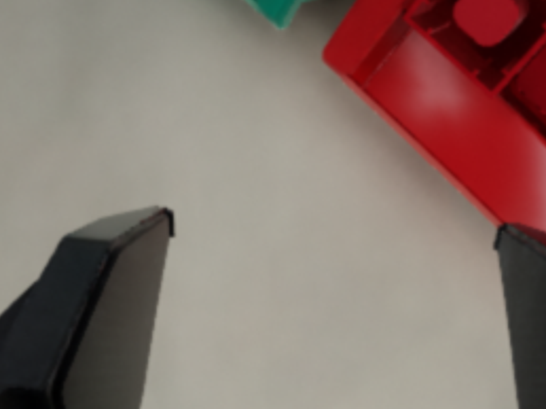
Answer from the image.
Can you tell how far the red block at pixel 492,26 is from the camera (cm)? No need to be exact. 14
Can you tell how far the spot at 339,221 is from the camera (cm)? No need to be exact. 20
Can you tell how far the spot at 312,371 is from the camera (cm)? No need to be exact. 19
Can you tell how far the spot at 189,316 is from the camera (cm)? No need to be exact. 19
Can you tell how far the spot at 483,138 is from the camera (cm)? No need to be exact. 16
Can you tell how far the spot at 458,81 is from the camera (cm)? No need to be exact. 16
